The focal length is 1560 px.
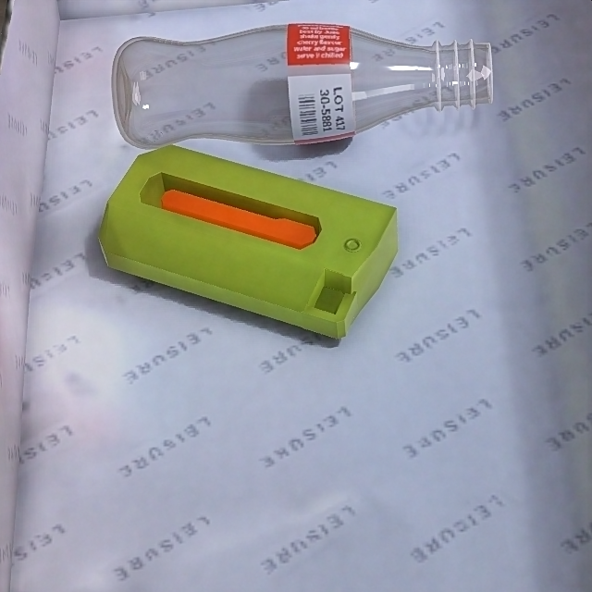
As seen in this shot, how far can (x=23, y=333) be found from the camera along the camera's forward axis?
39.4cm

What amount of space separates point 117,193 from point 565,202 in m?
0.118

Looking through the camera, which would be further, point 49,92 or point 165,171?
point 49,92

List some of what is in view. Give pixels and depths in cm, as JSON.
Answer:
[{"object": "green cutter", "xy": [303, 251], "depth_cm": 38.6}, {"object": "clear plastic bottle", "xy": [180, 101], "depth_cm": 41.6}]

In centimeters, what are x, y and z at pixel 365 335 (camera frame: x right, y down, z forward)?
(1.7, 1.0, 38.9)

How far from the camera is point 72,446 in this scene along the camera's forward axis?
37.7 centimetres

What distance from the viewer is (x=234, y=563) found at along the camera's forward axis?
1.161 ft

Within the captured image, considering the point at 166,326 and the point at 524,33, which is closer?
the point at 166,326

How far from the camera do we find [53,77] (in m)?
0.456

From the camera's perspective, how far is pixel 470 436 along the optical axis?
0.369m

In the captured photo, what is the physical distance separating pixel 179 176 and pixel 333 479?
0.303 ft

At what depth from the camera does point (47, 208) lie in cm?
42.5

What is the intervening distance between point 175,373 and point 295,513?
51 millimetres

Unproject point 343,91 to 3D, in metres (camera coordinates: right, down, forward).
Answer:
(0.013, -0.054, 0.410)

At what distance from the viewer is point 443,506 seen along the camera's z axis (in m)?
0.358

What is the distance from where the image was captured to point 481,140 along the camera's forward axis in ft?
1.407

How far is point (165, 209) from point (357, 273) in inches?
2.16
